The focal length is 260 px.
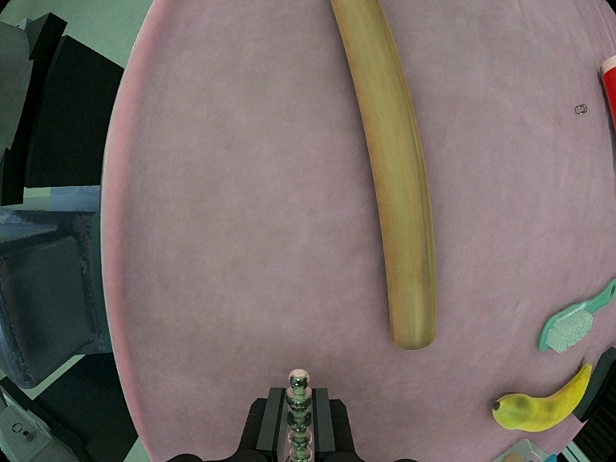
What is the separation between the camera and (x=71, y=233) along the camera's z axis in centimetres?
26.2

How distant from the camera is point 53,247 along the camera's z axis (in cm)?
22.2

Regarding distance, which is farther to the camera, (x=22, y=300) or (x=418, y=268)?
(x=22, y=300)

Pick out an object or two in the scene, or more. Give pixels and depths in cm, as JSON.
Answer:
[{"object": "wooden rod", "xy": [415, 233], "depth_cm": 10.7}, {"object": "beaded rod", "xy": [300, 439], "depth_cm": 9.5}, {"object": "yellow banana", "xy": [531, 412], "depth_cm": 12.6}, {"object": "green brush", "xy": [564, 329], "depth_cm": 13.0}]

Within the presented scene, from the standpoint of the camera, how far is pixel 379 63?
9.5cm

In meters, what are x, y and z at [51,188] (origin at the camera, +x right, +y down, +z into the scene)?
(-0.722, -0.119, 0.470)

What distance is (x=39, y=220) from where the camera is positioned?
0.742ft

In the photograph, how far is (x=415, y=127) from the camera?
0.102m

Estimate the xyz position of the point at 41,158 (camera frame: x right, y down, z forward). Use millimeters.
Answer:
(-236, -64, 136)

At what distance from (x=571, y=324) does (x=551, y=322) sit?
24 millimetres

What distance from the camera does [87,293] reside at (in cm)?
29.2

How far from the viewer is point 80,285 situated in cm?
27.8

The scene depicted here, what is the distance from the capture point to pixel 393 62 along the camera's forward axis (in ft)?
0.313

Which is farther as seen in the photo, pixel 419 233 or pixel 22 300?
pixel 22 300

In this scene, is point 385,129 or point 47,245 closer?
point 385,129

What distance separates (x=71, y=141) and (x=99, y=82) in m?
0.070

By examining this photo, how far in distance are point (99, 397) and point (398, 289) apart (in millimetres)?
505
